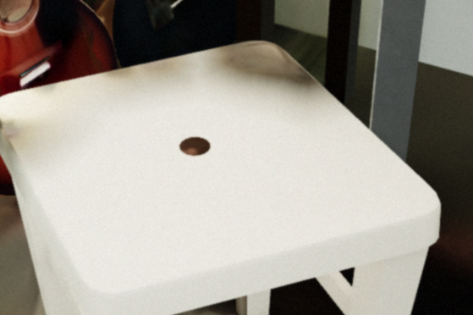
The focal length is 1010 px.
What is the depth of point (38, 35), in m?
1.581
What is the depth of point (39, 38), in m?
1.583
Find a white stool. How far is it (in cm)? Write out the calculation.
Location: (309, 163)
Endpoints: (20, 211), (440, 211)
Size in the image = 440 - 20 = 420 px
Real size ≈ 40.2 cm
Depth = focal length * real size / size in the image = 1010 * 40.2 / 420 = 96.7 cm
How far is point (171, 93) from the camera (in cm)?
110.3
